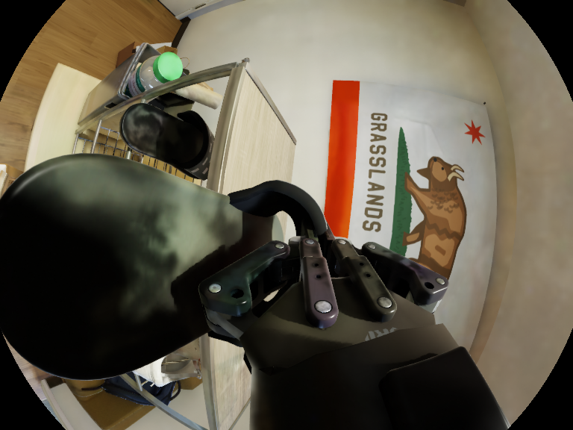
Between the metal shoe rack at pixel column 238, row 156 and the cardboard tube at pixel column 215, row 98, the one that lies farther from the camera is the cardboard tube.
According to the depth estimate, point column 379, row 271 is 12.4 cm from the camera.
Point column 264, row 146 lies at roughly 32.1 cm from the camera.
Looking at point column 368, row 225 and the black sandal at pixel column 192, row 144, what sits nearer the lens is the black sandal at pixel column 192, row 144.
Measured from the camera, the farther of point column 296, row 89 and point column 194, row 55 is point column 194, row 55.
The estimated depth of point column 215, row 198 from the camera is 12.4 cm.
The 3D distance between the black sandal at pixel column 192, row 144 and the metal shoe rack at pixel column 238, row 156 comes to 24.1 cm.
